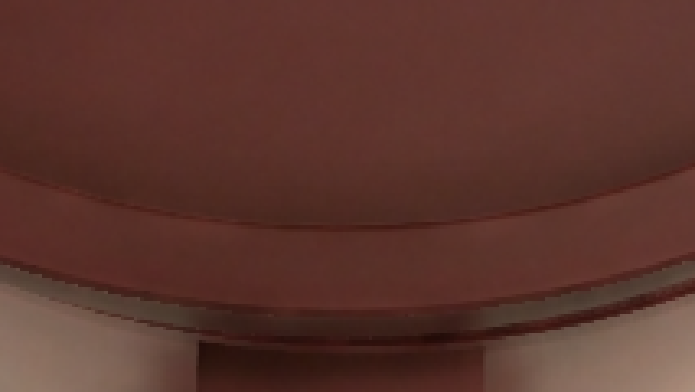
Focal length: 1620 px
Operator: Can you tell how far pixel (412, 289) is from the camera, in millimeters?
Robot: Approximately 109 mm.
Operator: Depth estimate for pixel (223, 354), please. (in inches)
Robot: Close to 4.6 in.
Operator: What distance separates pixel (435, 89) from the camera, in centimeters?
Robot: 12.8 cm or so.
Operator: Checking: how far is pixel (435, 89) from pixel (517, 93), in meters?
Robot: My estimate is 0.006 m.
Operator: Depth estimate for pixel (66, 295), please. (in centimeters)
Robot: Looks like 11.2 cm.
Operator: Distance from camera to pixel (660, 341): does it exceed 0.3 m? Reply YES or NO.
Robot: NO
